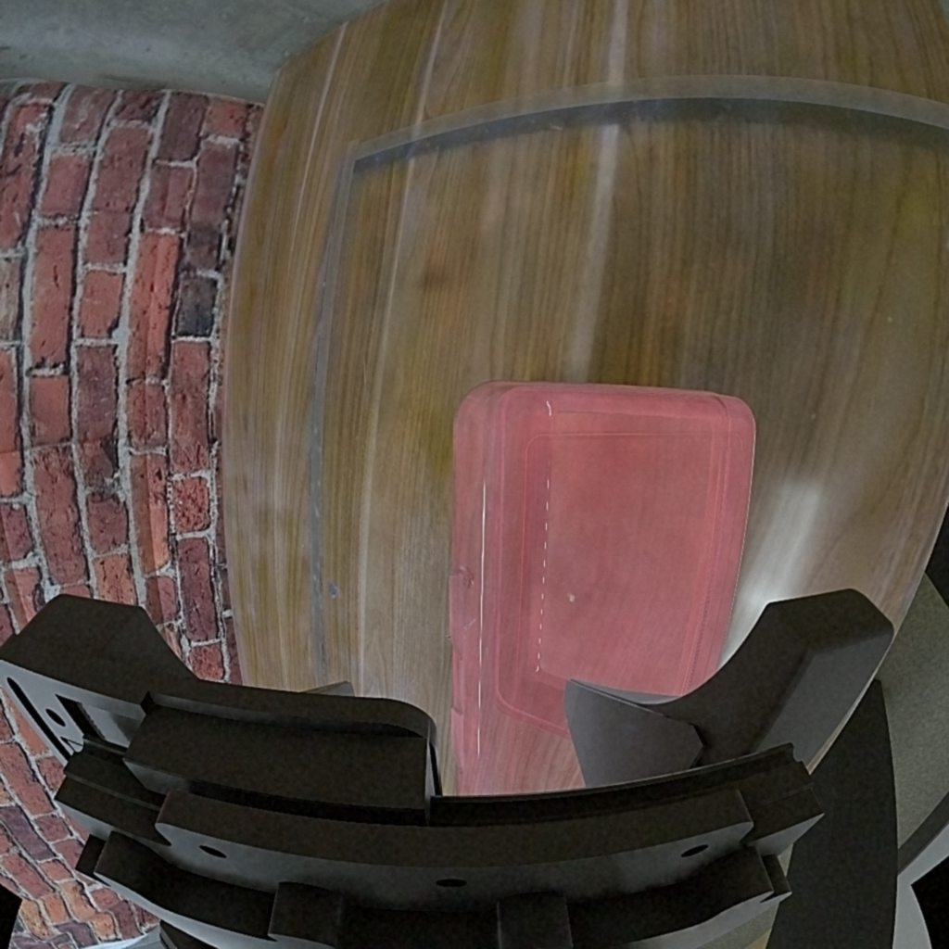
the surface at (426, 186) lateral offset from the gripper axis: 0.9 in left
vertical aim offset for the surface at (426, 186), gripper frame: 8.2 in up
the surface at (550, 105) depth: 9.5 in
required lateral move for the surface at (550, 105): right
end effector lateral offset to the surface at (689, 348): 4.8 in right
fingertip approach offset of the surface at (689, 348): 4.7 in
Gripper-view vertical move to the surface at (689, 348): up
